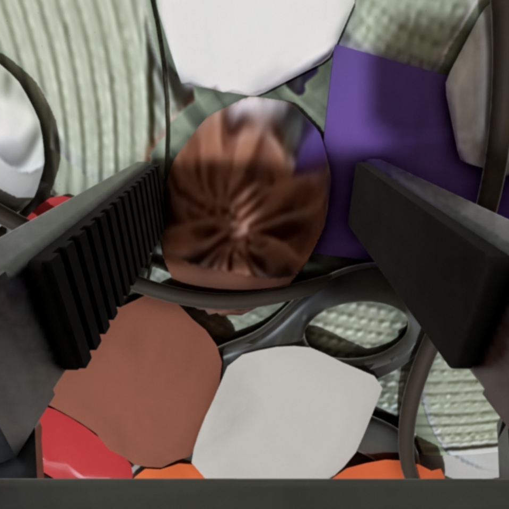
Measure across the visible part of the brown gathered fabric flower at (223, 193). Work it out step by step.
Physical size ≈ 5.3 cm
Endpoints: (163, 190), (328, 200)
Size in pixels = √((328 − 163)² + (200 − 190)²) = 165 px
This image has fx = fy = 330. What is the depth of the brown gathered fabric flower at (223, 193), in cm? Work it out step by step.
Distance from the camera = focal length × physical size / size in pixels = 330 × 5.3 / 165 = 10.6 cm
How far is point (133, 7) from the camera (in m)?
0.096
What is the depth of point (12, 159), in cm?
9.8
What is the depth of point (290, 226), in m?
0.105
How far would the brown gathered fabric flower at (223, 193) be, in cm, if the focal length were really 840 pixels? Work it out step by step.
Distance from the camera = focal length × physical size / size in pixels = 840 × 5.3 / 165 = 27.0 cm
